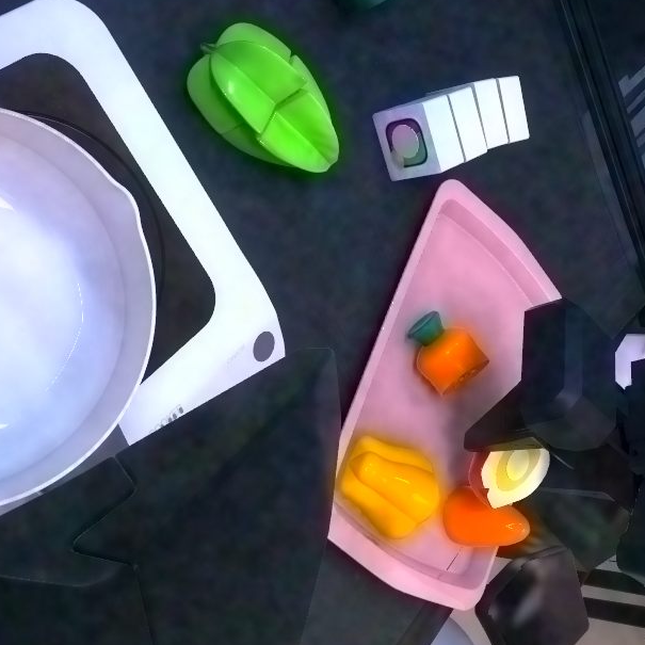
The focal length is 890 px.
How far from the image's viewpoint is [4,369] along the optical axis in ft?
1.013

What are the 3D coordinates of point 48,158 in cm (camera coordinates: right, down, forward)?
(-8.4, -5.1, 29.9)

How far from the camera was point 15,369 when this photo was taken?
31.1 cm

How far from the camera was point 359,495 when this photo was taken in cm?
45.0

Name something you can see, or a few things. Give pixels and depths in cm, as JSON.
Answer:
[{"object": "orange toy food", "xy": [461, 356], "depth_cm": 47.0}, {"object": "green toy food", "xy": [235, 75], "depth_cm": 37.7}, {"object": "bell pepper", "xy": [405, 489], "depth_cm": 45.3}]

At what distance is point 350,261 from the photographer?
0.466m

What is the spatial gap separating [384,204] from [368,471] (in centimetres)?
14.5

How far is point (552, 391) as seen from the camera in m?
0.369

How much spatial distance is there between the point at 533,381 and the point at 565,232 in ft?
0.850

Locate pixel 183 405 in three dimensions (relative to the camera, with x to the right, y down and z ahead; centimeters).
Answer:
(-5.2, 3.3, 35.8)

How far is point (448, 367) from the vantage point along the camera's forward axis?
18.52 inches

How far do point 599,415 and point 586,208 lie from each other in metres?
0.292

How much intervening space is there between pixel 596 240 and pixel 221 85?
0.360 metres

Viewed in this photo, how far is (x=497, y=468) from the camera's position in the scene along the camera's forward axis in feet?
1.528

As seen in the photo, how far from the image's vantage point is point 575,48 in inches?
24.23
